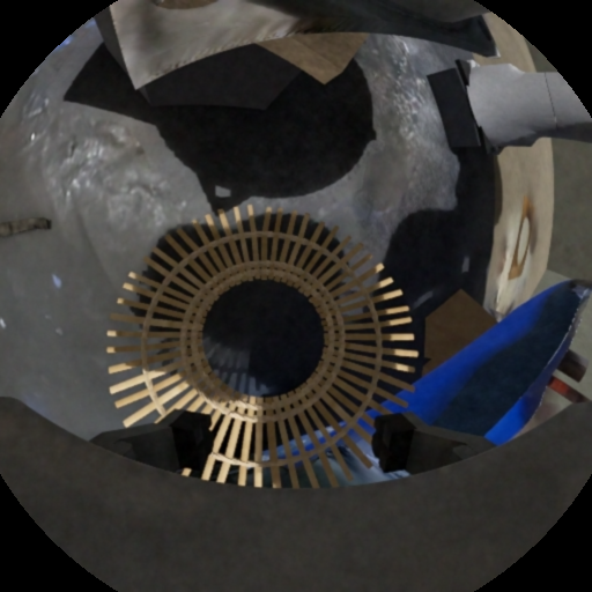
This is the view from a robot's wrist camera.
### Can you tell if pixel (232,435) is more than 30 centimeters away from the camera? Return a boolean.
false

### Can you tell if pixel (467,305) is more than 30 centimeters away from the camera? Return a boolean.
true

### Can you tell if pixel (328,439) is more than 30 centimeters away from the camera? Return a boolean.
false

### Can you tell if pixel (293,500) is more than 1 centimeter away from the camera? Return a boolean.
true

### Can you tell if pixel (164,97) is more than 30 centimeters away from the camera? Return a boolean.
false

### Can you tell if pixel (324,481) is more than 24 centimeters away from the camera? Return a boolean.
false

